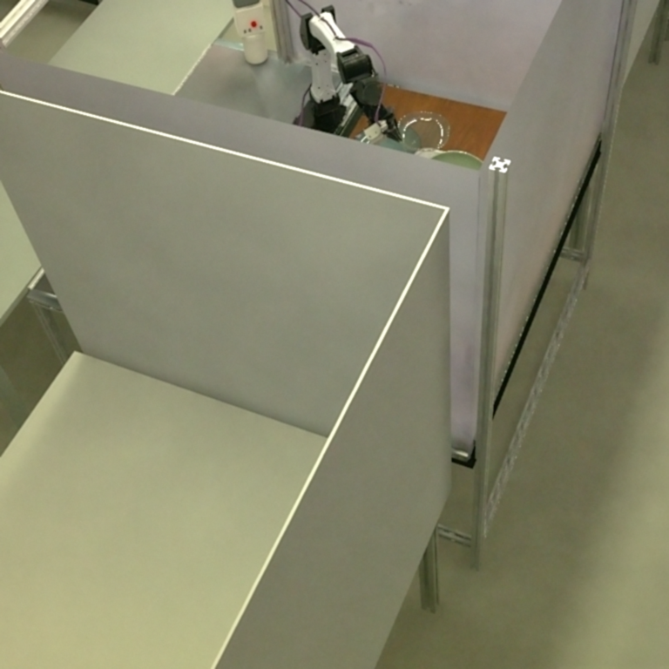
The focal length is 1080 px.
Relative to the camera, the clear glass plate at 434,125 sits at a depth of 3.02 m.
The z-distance from the camera to the white cylinder at 253,10 is 3.42 m.
In the real scene, the white cylinder at 253,10 and the clear glass plate at 434,125 are separated by 0.80 m, point to point.
The range from the camera to the spot at 84,533 is 2.62 m.
The spot at 545,256 appears at a camera distance of 2.97 m.
The range from the camera to the spot at 110,22 is 3.86 m.
The distance from the camera to the spot at 215,373 comes out to 2.70 m.
The spot at 290,96 and the spot at 537,212 differ in depth, and the closer of them is the spot at 537,212.
